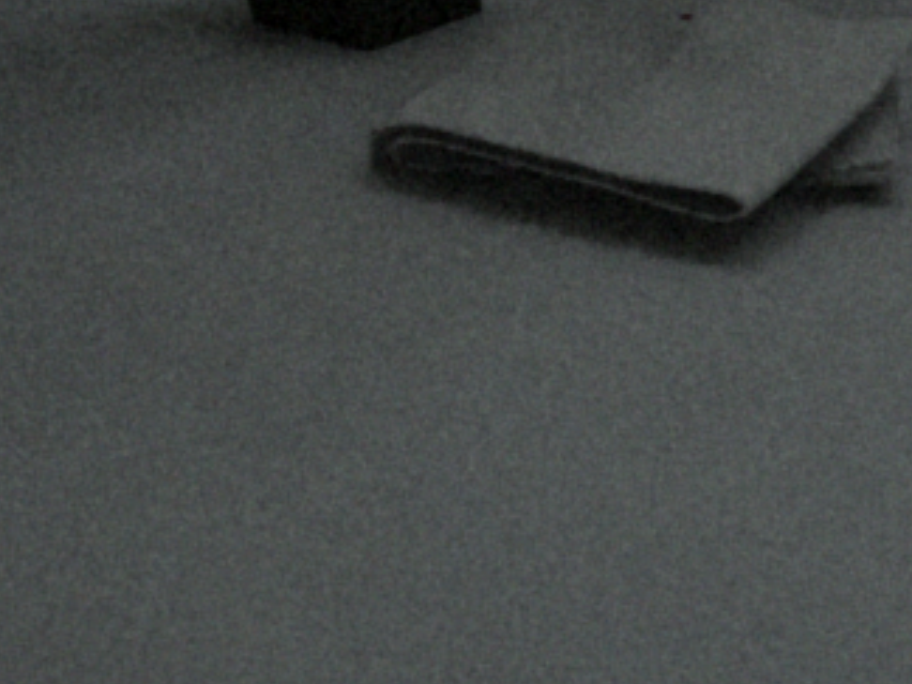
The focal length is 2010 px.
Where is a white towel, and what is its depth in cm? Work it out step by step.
Pixel: (798, 102)
Endpoints: (470, 59), (897, 115)
Apparent size = √((897 - 470)² + (115 - 59)²) = 431 px
Actual size ≈ 15.8 cm
Distance from the camera = focal length · actual size / apparent size = 2010 · 15.8 / 431 = 73.7 cm
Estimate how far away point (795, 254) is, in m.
0.634
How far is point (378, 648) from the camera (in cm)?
44.1
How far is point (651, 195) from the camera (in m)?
0.639
